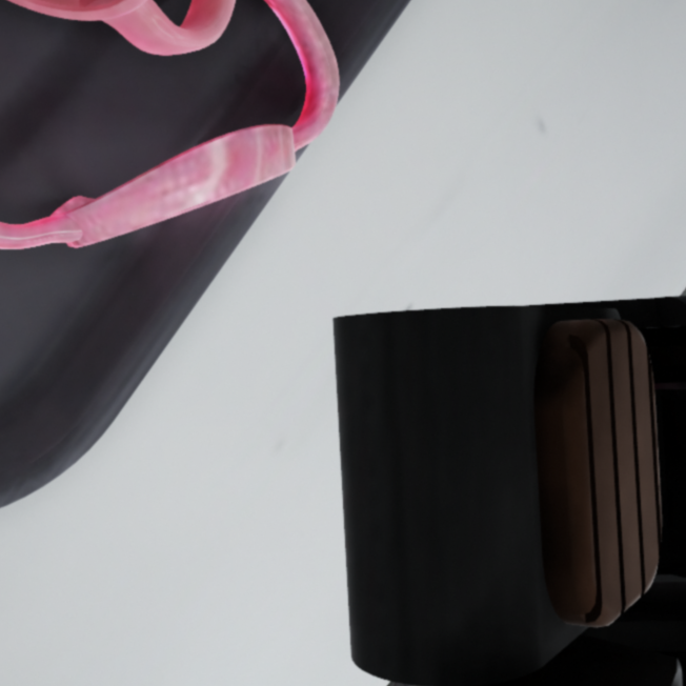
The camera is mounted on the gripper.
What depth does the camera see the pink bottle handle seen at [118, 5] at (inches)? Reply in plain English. Somewhere near 7.6 inches.
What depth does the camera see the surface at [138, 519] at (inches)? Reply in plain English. Somewhere near 12.6 inches.
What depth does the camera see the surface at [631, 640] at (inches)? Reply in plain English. Somewhere near 2.7 inches.
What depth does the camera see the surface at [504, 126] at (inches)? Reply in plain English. Somewhere near 14.2 inches.
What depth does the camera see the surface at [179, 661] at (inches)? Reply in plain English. Somewhere near 14.6 inches.
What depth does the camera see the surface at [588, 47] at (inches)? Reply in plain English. Somewhere near 14.7 inches.
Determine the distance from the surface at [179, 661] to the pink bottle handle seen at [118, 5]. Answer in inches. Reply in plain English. It's about 10.6 inches.
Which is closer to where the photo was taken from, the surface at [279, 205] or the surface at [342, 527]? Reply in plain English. the surface at [279, 205]
